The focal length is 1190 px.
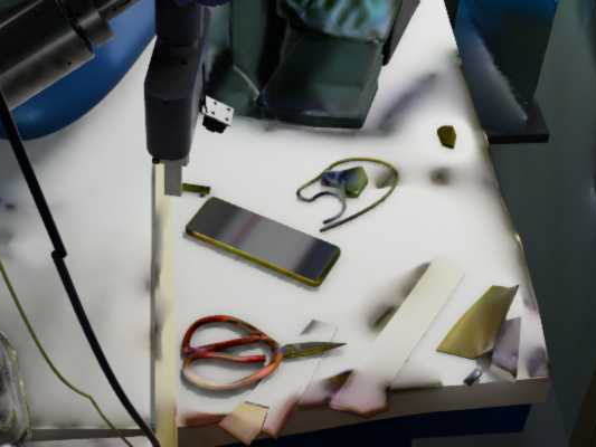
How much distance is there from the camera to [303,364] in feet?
4.176

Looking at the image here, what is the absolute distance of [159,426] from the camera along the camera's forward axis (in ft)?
3.930

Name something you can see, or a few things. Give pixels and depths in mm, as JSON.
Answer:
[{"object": "red handled scissors", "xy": [286, 352], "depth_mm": 1275}]

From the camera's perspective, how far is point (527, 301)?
4.461 feet

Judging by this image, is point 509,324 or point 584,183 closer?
point 509,324

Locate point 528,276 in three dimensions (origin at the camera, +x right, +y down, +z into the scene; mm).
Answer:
(268, 62, 1388)

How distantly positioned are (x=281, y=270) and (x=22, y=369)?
0.308 meters

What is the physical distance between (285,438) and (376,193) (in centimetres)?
33.5

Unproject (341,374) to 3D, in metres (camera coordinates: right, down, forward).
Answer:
(0.046, 0.161, 1.269)

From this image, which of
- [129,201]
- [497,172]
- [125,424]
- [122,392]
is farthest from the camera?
[497,172]

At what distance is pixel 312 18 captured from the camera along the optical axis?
1580 mm

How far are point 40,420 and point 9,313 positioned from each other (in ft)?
0.499

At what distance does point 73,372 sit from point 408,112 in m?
0.598

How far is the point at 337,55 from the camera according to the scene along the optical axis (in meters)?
1.561

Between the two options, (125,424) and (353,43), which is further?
(353,43)

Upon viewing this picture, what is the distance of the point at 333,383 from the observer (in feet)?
4.133

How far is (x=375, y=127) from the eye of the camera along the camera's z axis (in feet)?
5.135

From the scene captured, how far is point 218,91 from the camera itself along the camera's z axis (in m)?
1.603
